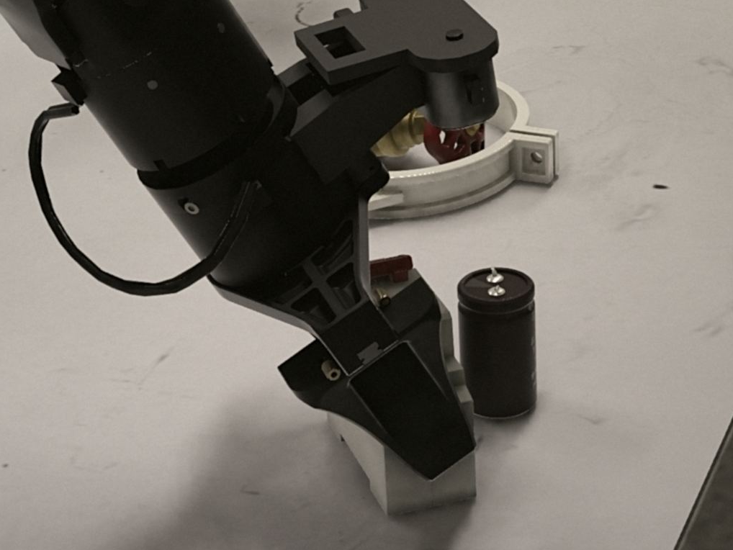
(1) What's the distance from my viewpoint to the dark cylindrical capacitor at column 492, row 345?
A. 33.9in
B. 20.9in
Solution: A.
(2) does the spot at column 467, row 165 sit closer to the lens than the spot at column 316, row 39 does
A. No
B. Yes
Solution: A.
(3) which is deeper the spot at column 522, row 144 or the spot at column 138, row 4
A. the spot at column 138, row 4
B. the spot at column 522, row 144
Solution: B.
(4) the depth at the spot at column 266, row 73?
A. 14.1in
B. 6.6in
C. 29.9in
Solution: C.
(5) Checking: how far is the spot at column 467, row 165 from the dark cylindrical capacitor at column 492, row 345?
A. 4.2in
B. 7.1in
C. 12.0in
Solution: B.
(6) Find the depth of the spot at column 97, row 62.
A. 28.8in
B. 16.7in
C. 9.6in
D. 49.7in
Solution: A.
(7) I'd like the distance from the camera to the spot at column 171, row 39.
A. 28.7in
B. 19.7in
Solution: A.
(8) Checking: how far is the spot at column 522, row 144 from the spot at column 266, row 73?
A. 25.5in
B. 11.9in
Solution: B.
